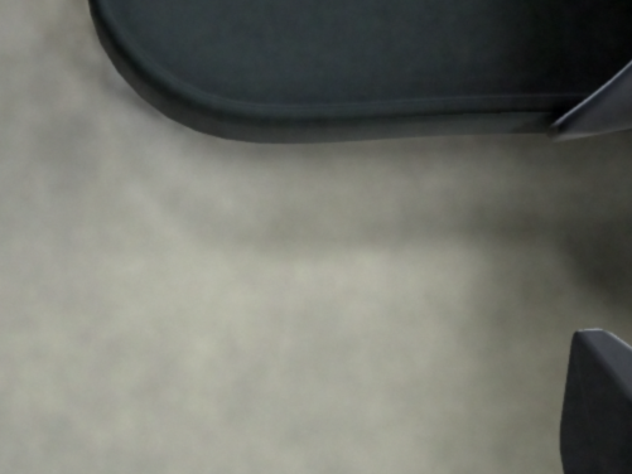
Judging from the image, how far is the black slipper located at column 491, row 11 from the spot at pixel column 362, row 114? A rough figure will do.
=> 5 cm
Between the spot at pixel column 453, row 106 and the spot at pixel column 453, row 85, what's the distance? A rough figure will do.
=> 1 cm
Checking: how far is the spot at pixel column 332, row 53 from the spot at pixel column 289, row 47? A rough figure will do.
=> 1 cm
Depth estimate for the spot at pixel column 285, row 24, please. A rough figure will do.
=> 31 cm
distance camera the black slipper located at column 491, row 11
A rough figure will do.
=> 32 cm
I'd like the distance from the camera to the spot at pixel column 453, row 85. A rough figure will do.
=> 31 cm
